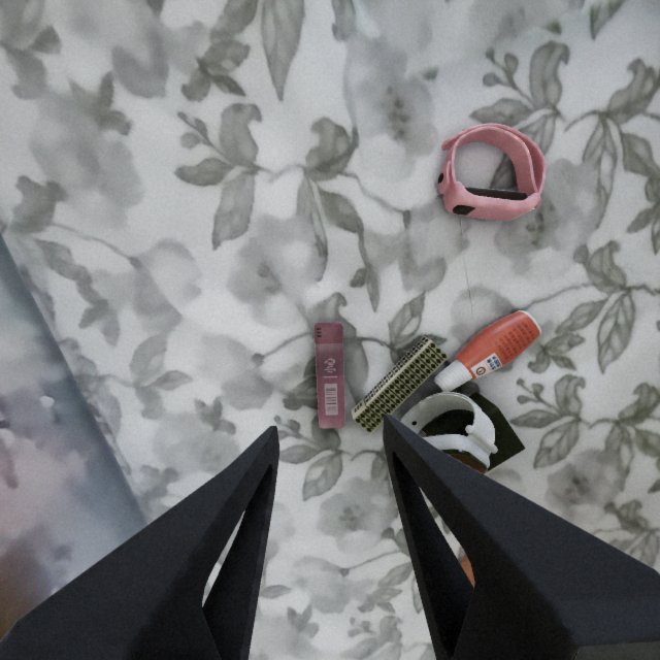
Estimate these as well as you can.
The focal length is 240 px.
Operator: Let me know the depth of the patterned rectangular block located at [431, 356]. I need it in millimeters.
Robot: 166 mm
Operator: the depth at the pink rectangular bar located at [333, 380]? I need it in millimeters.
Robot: 173 mm
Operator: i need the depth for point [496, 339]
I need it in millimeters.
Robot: 162 mm
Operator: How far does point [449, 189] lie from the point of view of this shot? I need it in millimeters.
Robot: 151 mm
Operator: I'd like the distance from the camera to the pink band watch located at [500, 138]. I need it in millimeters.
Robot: 147 mm
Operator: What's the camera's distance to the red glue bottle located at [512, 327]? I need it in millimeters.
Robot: 161 mm
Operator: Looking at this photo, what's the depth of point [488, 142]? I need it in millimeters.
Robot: 153 mm
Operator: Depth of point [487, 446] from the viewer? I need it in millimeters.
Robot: 141 mm
